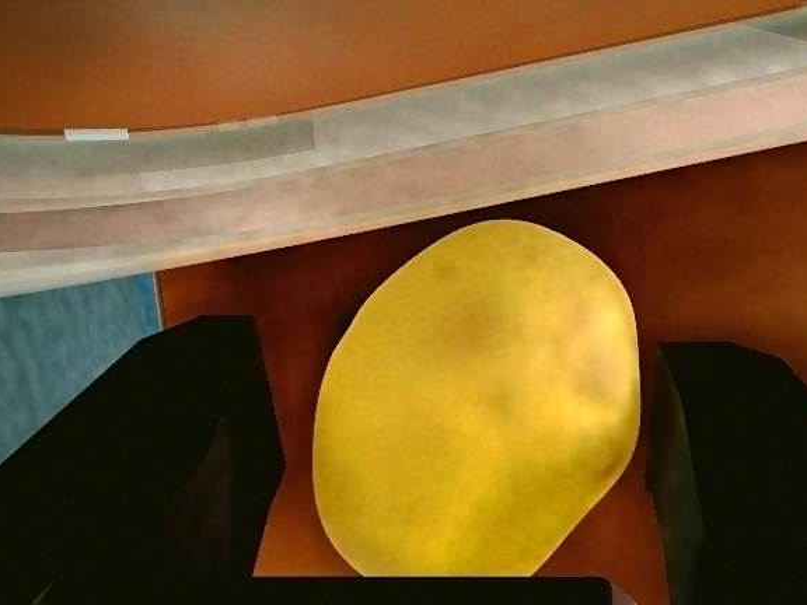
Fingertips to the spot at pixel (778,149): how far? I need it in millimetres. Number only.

54

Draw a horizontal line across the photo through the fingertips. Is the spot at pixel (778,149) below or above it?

above

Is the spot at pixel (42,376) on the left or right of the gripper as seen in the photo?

left

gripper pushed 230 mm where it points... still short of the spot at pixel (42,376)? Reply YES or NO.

NO

